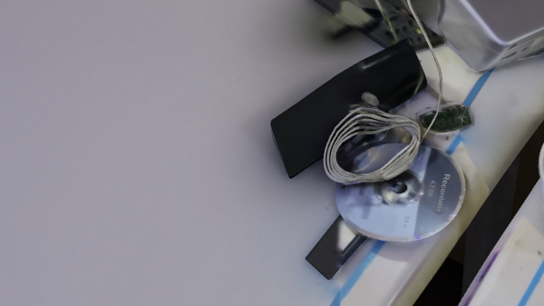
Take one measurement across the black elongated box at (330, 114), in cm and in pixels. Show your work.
True span: about 17.9 cm
Endpoints: (277, 151), (417, 56)
Span in pixels = sqrt((417 - 277)^2 + (151 - 56)^2) = 169 px
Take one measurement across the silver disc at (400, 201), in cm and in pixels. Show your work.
True span: about 11.9 cm
Endpoints: (348, 224), (463, 174)
Span in pixels = sqrt((463 - 348)^2 + (224 - 174)^2) = 125 px
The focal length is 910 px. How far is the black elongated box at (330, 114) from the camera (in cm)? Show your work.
Distance = focal length * true span / span in pixels = 910 * 17.9 / 169 = 96.4 cm
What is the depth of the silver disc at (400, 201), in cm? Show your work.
Distance = focal length * true span / span in pixels = 910 * 11.9 / 125 = 86.6 cm
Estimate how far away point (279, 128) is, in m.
0.899
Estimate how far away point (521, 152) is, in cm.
133.0
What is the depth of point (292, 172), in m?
0.891
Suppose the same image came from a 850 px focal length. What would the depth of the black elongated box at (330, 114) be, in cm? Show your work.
Distance = focal length * true span / span in pixels = 850 * 17.9 / 169 = 90.0 cm
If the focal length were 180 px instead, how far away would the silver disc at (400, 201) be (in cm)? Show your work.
Distance = focal length * true span / span in pixels = 180 * 11.9 / 125 = 17.1 cm
